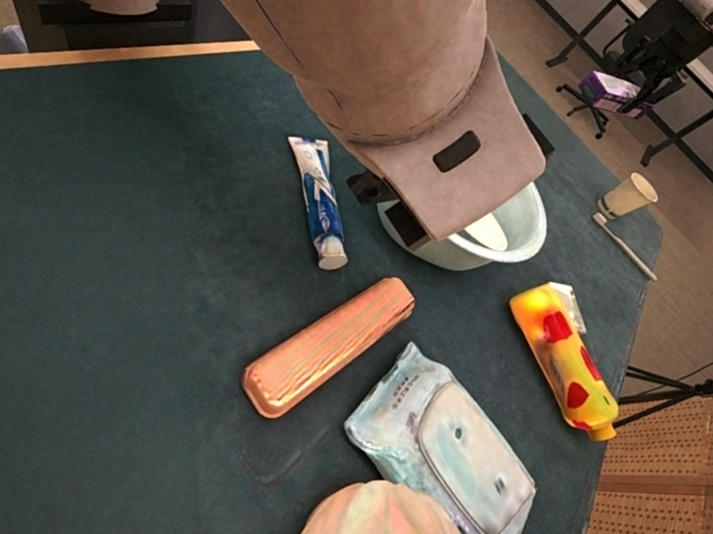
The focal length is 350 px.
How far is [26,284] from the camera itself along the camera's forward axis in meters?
0.27

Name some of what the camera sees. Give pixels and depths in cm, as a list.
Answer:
- white paper cup (624, 194): 74.1 cm
- pink toothbrush case (262, 383): 28.5 cm
- purple toothpaste box (602, 87): 68.2 cm

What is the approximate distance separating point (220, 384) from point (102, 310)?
0.361ft

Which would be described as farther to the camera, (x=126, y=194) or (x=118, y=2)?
(x=118, y=2)

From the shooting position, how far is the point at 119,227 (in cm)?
31.6

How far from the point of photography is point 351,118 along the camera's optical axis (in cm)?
14.7

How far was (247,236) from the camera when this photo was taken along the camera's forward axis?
0.37 m

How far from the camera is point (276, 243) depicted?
380mm

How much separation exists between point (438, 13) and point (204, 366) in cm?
29.3

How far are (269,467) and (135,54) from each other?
47.7cm

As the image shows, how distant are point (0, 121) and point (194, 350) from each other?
268 mm

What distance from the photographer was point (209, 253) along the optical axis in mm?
342

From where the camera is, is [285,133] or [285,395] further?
[285,133]

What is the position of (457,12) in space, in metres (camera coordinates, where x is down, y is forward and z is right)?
(-0.075, 0.102, 0.030)

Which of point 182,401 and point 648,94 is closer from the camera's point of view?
point 182,401

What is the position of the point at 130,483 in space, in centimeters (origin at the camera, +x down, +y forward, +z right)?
(14.8, 24.5, -15.5)

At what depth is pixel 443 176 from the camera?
6.45 inches

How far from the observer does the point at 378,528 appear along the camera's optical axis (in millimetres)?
227
